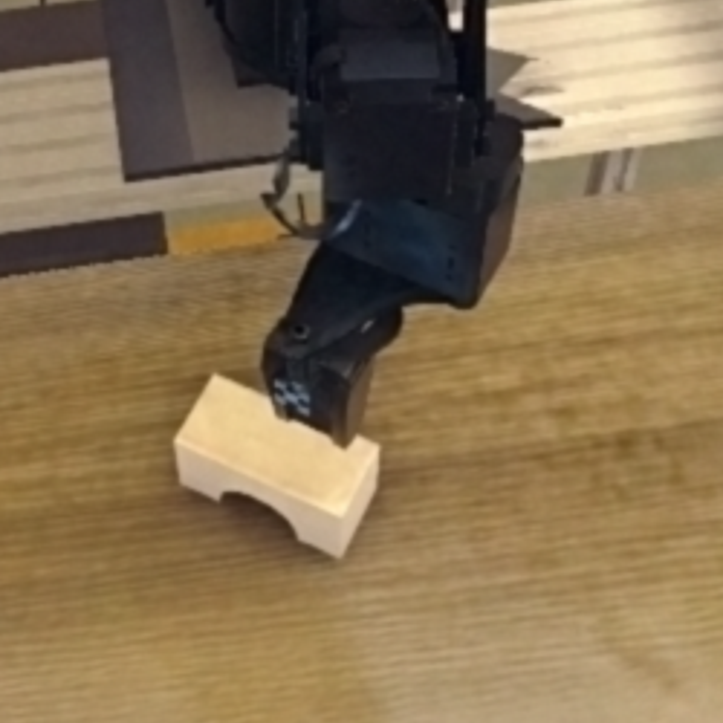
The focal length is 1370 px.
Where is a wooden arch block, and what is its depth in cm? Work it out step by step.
Pixel: (302, 472)
Edges: (185, 422), (366, 504)
Size in the image = sqrt((366 - 185)^2 + (504 - 422)^2) = 199 px
Actual size ≈ 6.6 cm
Distance from the camera = focal length * actual size / size in the image = 1370 * 6.6 / 199 = 45.4 cm
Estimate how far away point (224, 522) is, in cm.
47.1
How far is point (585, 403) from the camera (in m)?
0.495
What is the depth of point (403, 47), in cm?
31.4
